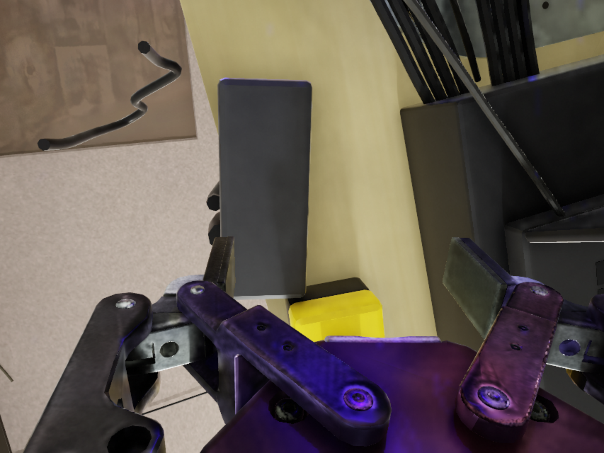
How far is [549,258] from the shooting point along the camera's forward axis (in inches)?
9.77

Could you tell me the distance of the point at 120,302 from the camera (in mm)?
103

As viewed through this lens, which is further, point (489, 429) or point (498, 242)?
point (498, 242)

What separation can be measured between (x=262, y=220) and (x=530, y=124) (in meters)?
0.18

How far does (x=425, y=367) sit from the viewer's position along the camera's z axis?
9.1cm

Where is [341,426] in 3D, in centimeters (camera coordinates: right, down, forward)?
(0.7, 3.5, 6.9)

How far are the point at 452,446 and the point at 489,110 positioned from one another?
0.19 metres

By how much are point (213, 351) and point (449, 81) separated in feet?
0.81

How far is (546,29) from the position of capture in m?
0.31

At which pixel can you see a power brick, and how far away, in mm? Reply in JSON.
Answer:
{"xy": [265, 139], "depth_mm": 270}

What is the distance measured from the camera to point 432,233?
0.32m

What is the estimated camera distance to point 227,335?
91 millimetres

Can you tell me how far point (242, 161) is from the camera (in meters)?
0.27

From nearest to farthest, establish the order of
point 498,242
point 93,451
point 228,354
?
1. point 93,451
2. point 228,354
3. point 498,242

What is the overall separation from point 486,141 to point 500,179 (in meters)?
0.03

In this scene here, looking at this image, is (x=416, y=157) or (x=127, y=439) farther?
(x=416, y=157)

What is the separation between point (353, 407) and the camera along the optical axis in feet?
0.23

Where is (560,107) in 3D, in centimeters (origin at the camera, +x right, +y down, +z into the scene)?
(15.5, -7.1, 24.6)
